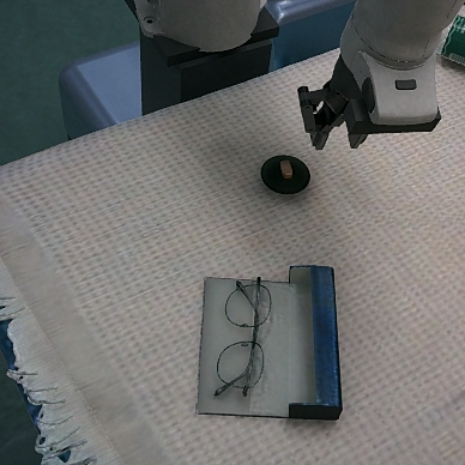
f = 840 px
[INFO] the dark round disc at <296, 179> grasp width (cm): 6.1
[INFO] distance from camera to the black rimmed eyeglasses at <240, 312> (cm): 90.7
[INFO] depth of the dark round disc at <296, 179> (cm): 102.2
